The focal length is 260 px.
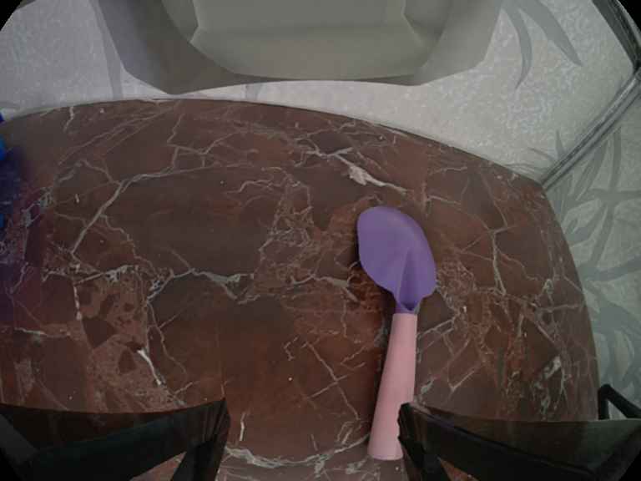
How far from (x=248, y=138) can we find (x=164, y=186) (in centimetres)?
9.7

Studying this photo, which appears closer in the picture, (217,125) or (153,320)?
(153,320)

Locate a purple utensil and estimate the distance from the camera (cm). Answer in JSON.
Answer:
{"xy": [413, 264], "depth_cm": 18.7}

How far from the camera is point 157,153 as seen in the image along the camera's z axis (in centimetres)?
21.1

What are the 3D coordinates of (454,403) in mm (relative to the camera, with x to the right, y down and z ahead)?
(110, 134, 168)

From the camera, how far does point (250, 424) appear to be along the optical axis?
0.440 ft

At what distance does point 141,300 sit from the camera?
0.498 feet

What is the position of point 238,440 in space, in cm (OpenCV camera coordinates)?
(-5.1, 12.5, 12.7)

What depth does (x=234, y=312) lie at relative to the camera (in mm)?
167

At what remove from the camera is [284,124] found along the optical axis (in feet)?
0.88

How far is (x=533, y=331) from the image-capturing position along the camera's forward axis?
224 mm

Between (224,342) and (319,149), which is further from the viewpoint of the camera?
(319,149)

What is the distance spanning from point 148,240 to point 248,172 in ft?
0.34

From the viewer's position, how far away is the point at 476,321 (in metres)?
0.21

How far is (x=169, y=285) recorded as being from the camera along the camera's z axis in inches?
6.41

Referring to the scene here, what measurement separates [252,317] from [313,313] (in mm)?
43

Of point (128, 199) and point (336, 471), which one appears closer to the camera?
point (336, 471)

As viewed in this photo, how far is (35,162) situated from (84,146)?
0.259 feet
